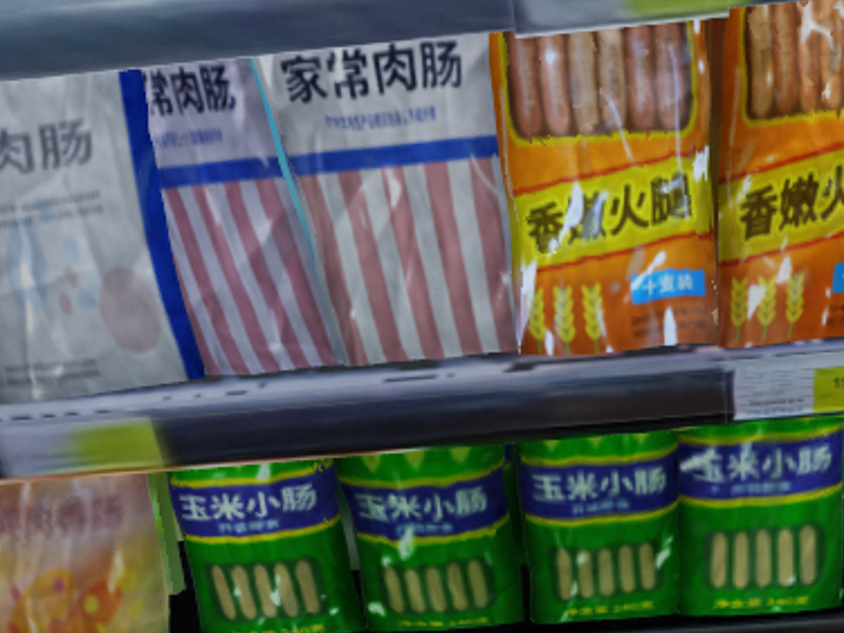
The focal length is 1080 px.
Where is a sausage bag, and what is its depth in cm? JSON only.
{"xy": [230, 281], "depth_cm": 60.1}
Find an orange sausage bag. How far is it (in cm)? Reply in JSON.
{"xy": [791, 243], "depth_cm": 57.2}
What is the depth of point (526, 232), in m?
0.590
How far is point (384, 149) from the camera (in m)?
0.584
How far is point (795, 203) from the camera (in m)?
0.568
